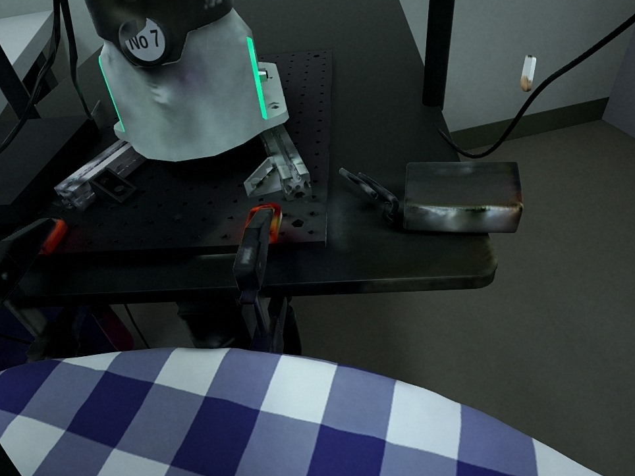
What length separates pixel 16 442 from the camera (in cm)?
27.6

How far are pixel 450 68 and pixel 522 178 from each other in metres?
0.493

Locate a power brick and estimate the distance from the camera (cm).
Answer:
[436,197], 35.6 cm

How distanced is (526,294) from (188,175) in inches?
43.29

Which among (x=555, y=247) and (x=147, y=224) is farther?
(x=555, y=247)

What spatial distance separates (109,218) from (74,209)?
4.8 cm

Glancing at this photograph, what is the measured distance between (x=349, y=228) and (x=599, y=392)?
37.98 inches

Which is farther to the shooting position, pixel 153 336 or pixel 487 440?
pixel 153 336

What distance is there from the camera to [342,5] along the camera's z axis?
2.942 feet

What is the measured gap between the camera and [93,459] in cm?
26.3

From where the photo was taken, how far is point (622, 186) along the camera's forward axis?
1566 millimetres

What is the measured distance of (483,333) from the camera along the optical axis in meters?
1.161

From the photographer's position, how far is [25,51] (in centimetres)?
91.6

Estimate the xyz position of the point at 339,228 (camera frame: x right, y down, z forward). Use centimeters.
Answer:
(2.0, -0.8, 38.6)

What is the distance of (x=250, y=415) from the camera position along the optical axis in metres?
0.275

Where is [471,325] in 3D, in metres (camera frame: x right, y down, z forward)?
(0.420, 0.239, 1.183)

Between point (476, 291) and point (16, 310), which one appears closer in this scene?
point (16, 310)

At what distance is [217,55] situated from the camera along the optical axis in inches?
14.87
